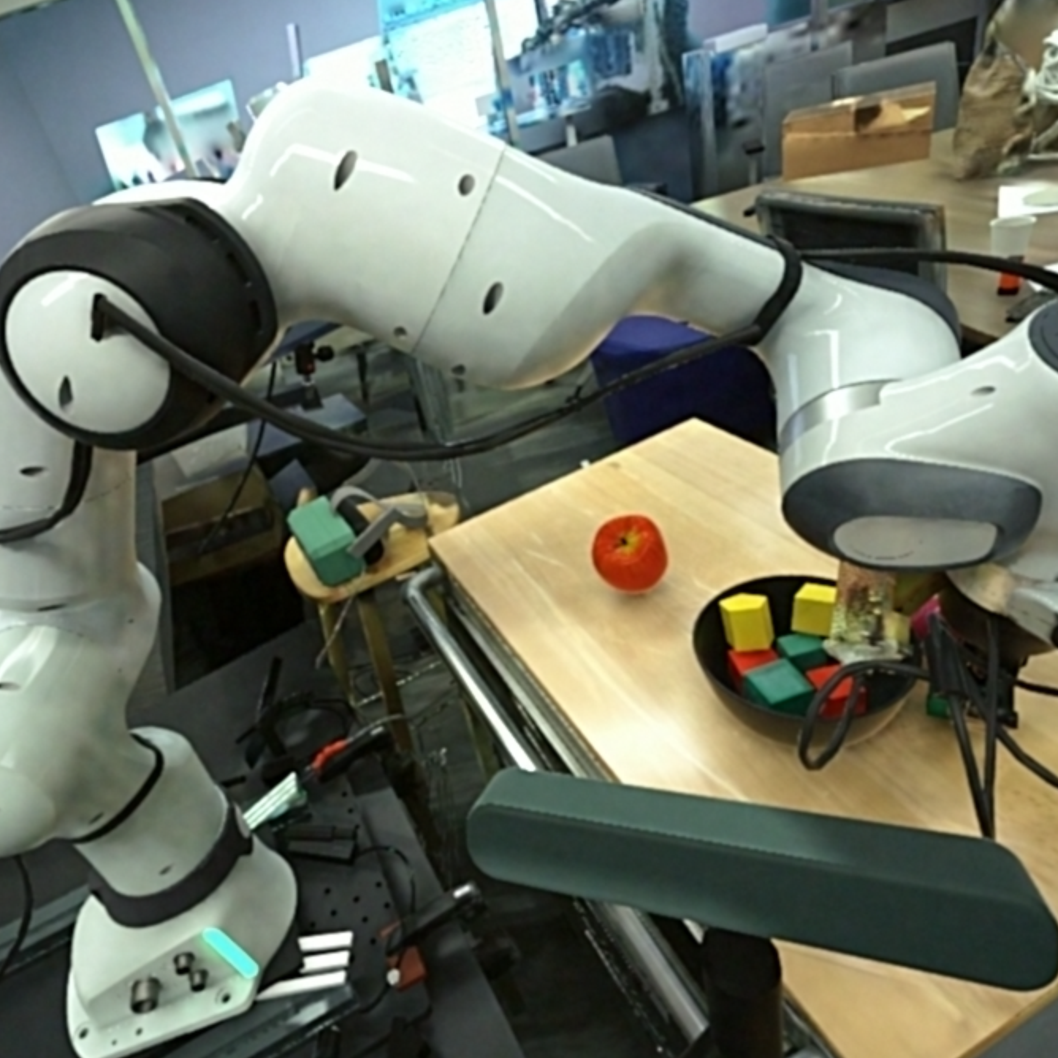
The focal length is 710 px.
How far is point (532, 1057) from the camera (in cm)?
119.7
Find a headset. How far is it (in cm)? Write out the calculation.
Position in the image: (341, 547)
Endpoints: (340, 487), (383, 552)
Size in pixels = √((383 − 340)² + (552 − 487)²) = 78 px
Actual size ≈ 12.4 cm
Depth = focal length × actual size ÷ size in pixels = 710 × 12.4 ÷ 78 = 112.9 cm
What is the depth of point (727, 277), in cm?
40.4
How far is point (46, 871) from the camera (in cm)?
87.5
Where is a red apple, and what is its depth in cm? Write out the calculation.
Position in the image: (618, 544)
Endpoints: (590, 553), (668, 553)
Size in pixels = 668 − 590 = 78 px
Actual size ≈ 7.9 cm
Depth = focal length × actual size ÷ size in pixels = 710 × 7.9 ÷ 78 = 71.9 cm
